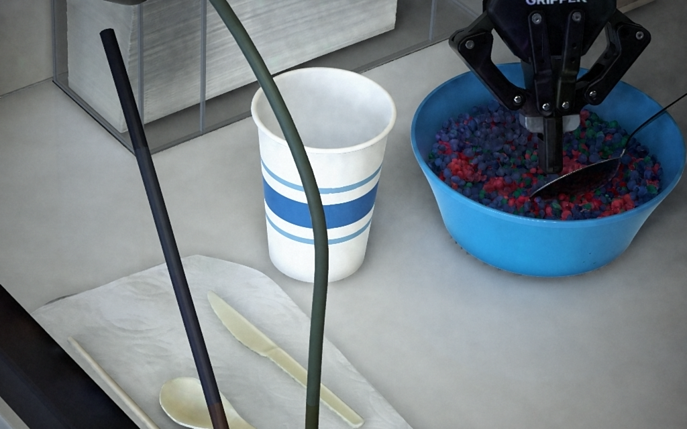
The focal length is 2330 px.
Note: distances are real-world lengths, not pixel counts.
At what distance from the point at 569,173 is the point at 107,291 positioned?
0.30 meters

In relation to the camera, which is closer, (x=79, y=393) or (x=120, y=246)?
(x=79, y=393)

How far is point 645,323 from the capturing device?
145.0 cm

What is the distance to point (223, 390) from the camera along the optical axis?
54.32 inches

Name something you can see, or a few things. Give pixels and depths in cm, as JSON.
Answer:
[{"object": "blue bowl", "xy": [517, 237], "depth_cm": 144.3}]

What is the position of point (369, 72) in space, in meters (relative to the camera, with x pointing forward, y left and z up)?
(1.653, -0.018, 0.100)

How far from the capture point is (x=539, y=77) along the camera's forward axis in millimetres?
1458

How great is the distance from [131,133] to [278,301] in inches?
32.39

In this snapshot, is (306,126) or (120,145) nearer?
(306,126)

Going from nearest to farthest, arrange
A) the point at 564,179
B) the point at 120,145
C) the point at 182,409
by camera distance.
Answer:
the point at 182,409, the point at 564,179, the point at 120,145

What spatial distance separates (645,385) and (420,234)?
0.625 feet

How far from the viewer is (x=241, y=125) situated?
5.233 ft

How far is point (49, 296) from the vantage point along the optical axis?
1443mm

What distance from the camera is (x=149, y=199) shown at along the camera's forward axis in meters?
0.62

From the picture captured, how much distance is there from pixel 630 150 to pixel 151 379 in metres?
0.36

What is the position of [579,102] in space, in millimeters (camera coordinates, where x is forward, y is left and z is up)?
(1474, -149, 71)

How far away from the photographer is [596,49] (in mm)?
1690

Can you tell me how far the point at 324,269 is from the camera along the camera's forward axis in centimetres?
55.5
